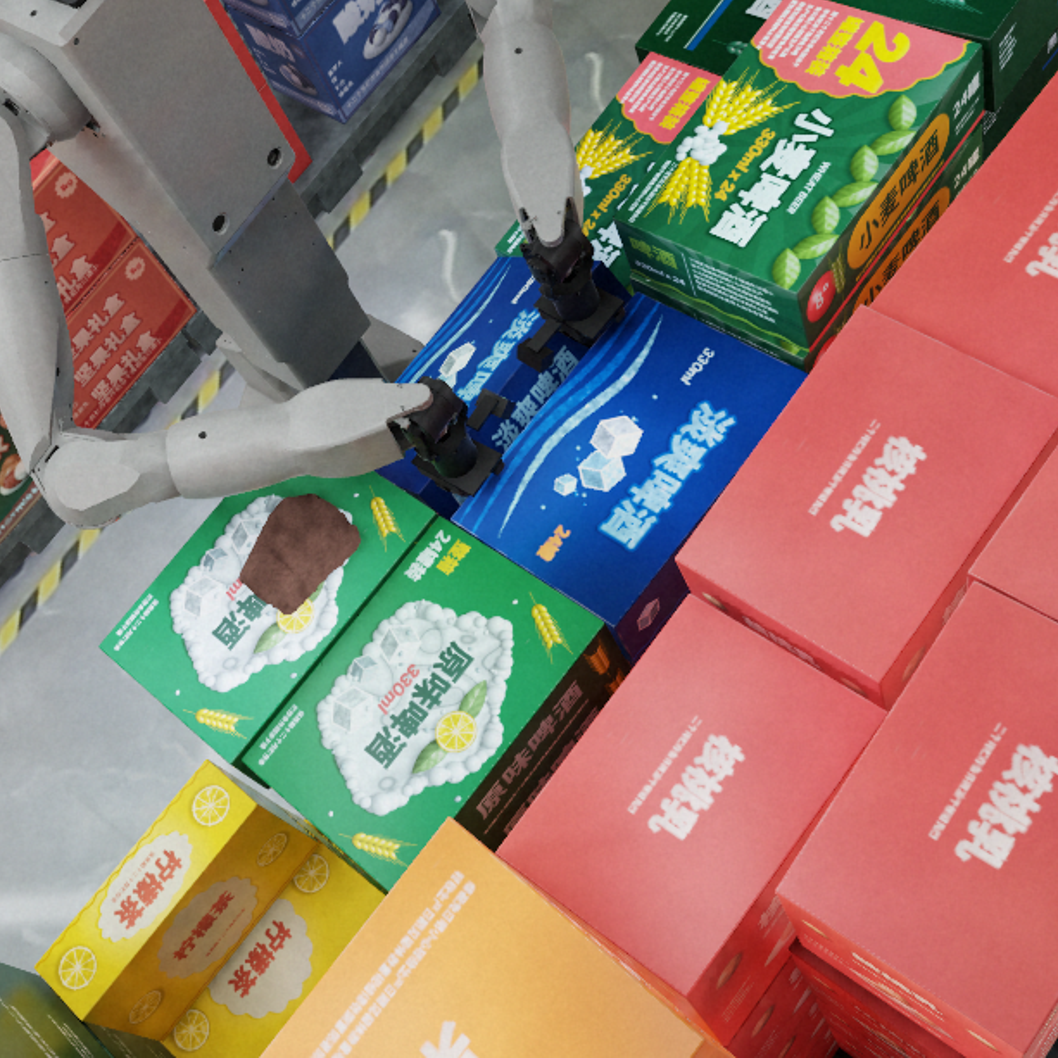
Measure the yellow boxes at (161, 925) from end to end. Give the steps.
Real span ≈ 40.7 cm
Edges: (84, 1021), (267, 797)
Span in the image = sqrt((267 - 84)^2 + (1021 - 797)^2) = 289 px
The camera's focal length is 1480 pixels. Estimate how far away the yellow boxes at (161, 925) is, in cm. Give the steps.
Distance from the camera = focal length * real span / span in the image = 1480 * 40.7 / 289 = 208.4 cm
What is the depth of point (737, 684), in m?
1.527
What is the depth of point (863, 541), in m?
1.520
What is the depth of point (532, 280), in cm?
208.8
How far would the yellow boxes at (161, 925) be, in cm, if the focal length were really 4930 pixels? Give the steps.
Distance from the camera = focal length * real span / span in the image = 4930 * 40.7 / 289 = 694.3 cm
